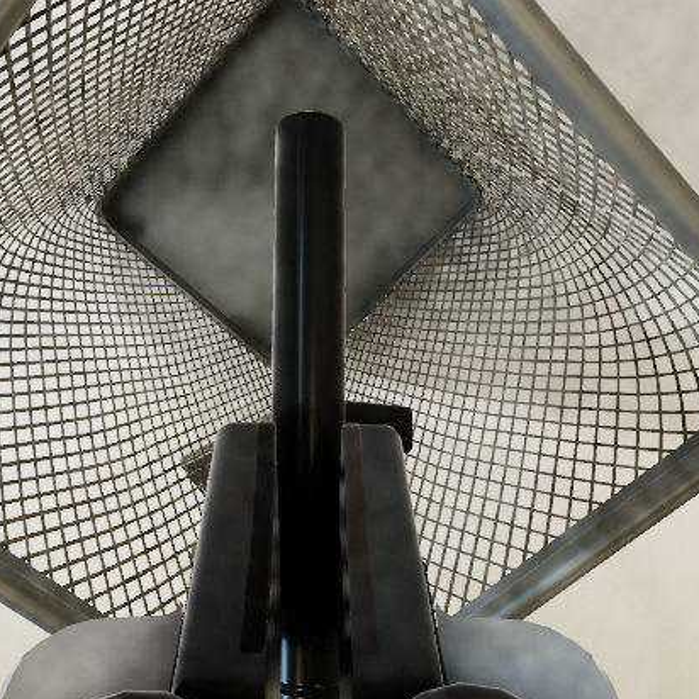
Estimate the camera's range to point x=569, y=536.
(1) 31.8 centimetres
(2) 10.6 centimetres
(3) 18.3 centimetres
(2) 10.6 centimetres
Which of point x=282, y=180 or point x=240, y=489 is the shorter distance from the camera?
(1) point x=282, y=180
(2) point x=240, y=489
(2) point x=240, y=489
Under 10 centimetres from the camera, point x=382, y=572?
(1) No
(2) Yes
(2) Yes
Give the depth of point x=294, y=399 relative to the camera.
(1) 8.6 centimetres
(2) 14.5 centimetres
(3) 5.1 centimetres
(1) 8.6 centimetres
Looking at this photo, what's the depth of point x=253, y=548?
(1) 9.5 centimetres
(2) 6.1 centimetres
(2) 6.1 centimetres
Find the distance between point x=621, y=117 and the camera.
(1) 7.9 centimetres
(2) 14.9 centimetres
(1) 7.9 centimetres
